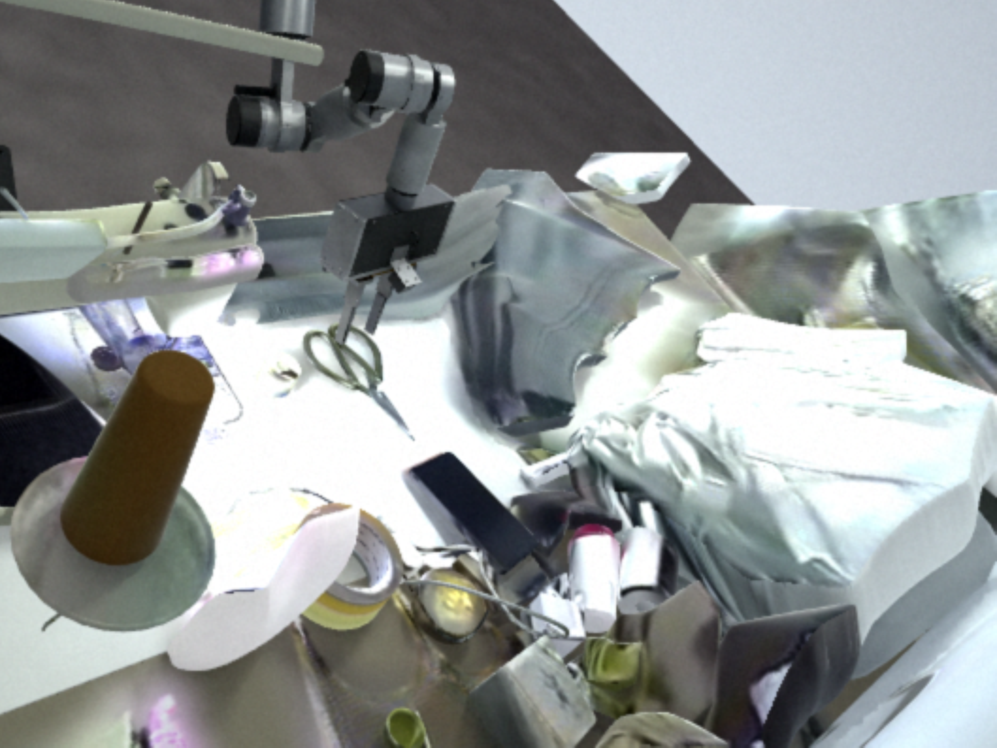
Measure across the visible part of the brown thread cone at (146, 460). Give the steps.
Physical span ≈ 5.0 cm
Edges: (98, 436), (184, 479)
Span in pixels = sqrt((184 - 98)^2 + (479 - 436)^2) = 96 px
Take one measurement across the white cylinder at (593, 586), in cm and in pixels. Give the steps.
Physical span ≈ 12.0 cm
Edges: (593, 524), (593, 633)
Span in pixels = 633 - 524 = 109 px
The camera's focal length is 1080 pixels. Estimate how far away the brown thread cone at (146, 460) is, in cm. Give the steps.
Depth = focal length * physical span / span in pixels = 1080 * 5.0 / 96 = 56.2 cm
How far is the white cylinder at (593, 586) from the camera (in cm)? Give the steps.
Depth = focal length * physical span / span in pixels = 1080 * 12.0 / 109 = 118.9 cm
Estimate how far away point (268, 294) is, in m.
1.31
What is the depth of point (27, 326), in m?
1.11
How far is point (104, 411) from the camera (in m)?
1.07
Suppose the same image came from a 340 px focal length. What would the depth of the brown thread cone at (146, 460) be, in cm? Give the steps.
Depth = focal length * physical span / span in pixels = 340 * 5.0 / 96 = 17.7 cm
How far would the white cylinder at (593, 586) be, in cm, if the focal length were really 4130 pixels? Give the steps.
Depth = focal length * physical span / span in pixels = 4130 * 12.0 / 109 = 454.7 cm
